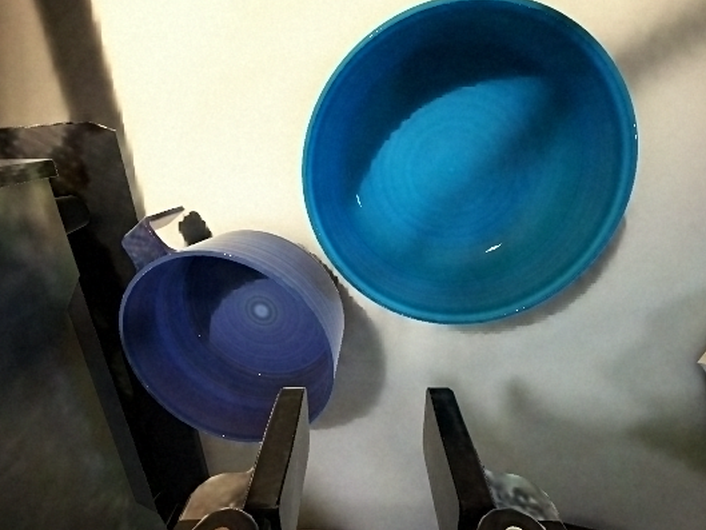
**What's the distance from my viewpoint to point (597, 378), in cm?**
Point (597, 378) sits about 20.9cm away.

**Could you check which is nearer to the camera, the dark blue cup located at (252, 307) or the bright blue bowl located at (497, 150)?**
The bright blue bowl is in front.

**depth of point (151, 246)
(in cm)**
I'd say 17.9cm.

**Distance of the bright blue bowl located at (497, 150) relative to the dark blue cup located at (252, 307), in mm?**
Estimated: 153mm.

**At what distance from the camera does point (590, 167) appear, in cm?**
I'd estimate 15.1cm.

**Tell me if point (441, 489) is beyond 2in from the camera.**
yes

